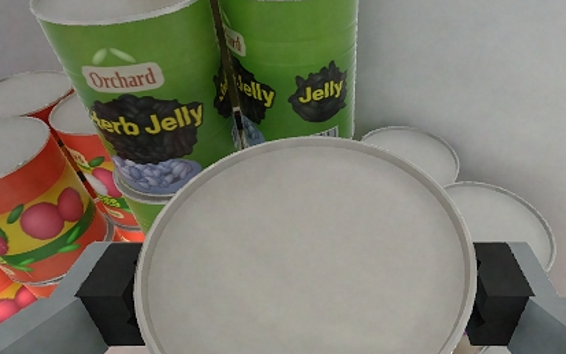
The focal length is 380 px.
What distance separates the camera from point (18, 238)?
0.32m

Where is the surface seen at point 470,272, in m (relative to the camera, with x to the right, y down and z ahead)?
(0.040, 0.020, 0.075)

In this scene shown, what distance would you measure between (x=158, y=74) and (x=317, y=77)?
0.09 meters

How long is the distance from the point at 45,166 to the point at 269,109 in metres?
0.18

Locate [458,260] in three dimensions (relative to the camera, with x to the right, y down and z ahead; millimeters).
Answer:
(40, 18, 80)

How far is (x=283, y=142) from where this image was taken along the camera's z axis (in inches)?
4.46

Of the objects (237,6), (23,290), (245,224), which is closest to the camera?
(245,224)

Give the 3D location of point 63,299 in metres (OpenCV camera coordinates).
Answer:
(-0.042, 0.024, 0.083)

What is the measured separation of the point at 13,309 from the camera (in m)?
0.41

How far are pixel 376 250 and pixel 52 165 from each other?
0.996 ft

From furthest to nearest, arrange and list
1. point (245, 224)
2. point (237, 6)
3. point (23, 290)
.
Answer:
point (23, 290)
point (237, 6)
point (245, 224)

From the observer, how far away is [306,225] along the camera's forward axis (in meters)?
0.09

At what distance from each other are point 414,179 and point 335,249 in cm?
3.2

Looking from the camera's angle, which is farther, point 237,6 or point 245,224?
point 237,6

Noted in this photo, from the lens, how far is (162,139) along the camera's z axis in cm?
22.4

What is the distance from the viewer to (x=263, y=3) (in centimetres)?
19.0

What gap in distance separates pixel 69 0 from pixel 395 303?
213mm

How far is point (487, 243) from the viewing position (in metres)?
0.08

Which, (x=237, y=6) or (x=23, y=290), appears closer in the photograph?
(x=237, y=6)

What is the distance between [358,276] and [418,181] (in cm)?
3.4

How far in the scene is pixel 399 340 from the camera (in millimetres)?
70

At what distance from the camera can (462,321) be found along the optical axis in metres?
0.07
